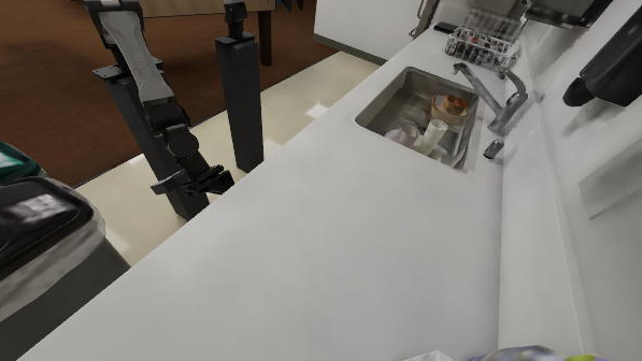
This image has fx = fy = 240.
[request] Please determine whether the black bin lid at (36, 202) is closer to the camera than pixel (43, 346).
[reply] Nope.
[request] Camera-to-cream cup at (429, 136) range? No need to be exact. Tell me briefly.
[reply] Depth: 88 cm.
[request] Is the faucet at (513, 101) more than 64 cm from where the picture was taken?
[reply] Yep.
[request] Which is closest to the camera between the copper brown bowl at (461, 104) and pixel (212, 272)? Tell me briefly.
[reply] It's pixel (212, 272).
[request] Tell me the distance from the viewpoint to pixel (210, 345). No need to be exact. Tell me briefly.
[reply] About 37 cm.
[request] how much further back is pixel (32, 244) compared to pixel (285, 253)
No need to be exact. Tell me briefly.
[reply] By about 16 cm.
